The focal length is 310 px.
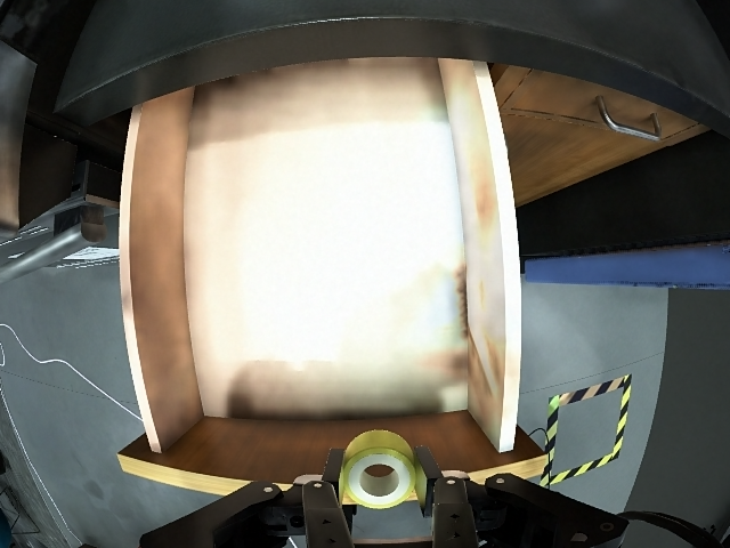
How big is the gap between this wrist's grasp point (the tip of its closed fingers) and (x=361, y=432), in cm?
11.5

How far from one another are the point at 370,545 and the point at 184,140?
0.344m

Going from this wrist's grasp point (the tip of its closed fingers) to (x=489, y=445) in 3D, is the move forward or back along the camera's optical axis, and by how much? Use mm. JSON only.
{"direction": "forward", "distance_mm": 61}

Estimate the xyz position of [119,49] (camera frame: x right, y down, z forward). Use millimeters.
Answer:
(-169, -154, 129)

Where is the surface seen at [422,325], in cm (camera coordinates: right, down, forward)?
(5.1, 4.6, 27.2)

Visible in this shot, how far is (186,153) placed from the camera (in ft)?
0.887

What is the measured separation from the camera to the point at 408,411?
0.273m

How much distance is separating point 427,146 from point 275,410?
0.286m

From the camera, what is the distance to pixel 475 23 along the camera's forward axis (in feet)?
0.422

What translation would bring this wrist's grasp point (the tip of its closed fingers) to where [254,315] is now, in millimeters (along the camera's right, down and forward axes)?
(-108, -59, 131)

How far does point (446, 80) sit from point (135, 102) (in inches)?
10.63

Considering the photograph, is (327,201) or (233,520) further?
(327,201)

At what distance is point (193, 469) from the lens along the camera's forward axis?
177mm

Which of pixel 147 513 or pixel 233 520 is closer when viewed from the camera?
pixel 233 520

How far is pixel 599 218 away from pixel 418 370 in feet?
1.828

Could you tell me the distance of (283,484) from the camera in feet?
0.569

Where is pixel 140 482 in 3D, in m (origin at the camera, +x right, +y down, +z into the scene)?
(-1.085, 1.007, 1.008)

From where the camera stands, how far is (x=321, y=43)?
0.487 feet

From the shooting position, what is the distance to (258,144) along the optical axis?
0.271 meters

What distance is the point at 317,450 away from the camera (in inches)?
8.64

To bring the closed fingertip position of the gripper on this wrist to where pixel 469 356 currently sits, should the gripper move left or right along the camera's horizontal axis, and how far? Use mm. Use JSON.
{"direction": "right", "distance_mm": 87}

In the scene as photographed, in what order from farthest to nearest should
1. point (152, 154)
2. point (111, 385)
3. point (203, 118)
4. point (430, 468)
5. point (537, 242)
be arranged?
1. point (111, 385)
2. point (537, 242)
3. point (203, 118)
4. point (152, 154)
5. point (430, 468)

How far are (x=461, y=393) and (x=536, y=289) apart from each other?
887 mm

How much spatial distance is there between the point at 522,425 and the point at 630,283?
2.595 ft

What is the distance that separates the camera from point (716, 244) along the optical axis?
24.0 cm

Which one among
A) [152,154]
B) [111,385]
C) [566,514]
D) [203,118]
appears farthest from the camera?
[111,385]

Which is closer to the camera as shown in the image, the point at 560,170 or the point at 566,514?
the point at 566,514
